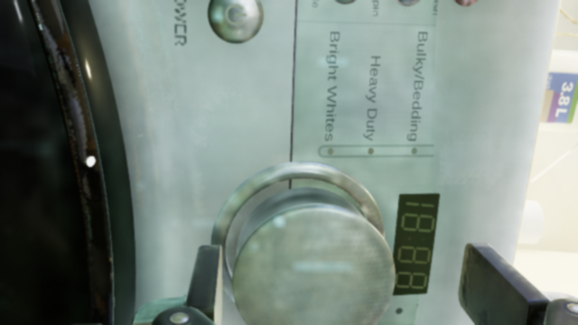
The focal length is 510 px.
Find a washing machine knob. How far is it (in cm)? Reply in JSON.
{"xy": [295, 255], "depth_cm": 15.2}
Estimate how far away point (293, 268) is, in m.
0.153
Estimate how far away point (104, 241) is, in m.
0.158
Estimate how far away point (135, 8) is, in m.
0.153
